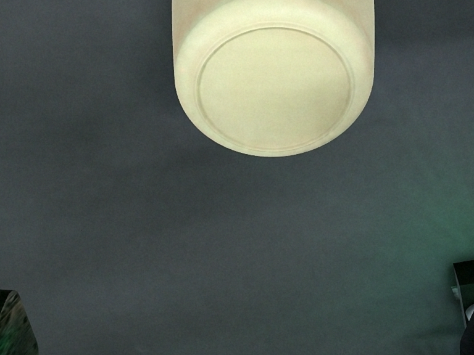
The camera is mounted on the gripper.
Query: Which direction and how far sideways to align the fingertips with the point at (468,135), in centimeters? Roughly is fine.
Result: Right 11 centimeters
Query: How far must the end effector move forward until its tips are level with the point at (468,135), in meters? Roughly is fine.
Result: 0.15 meters
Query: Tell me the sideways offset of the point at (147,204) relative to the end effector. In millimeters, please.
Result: Left 57 millimeters
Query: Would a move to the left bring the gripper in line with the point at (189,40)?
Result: Yes
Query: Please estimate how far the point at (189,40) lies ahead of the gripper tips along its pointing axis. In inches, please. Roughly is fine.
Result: 2 inches
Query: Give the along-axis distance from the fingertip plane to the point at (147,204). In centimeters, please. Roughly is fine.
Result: 16 centimeters
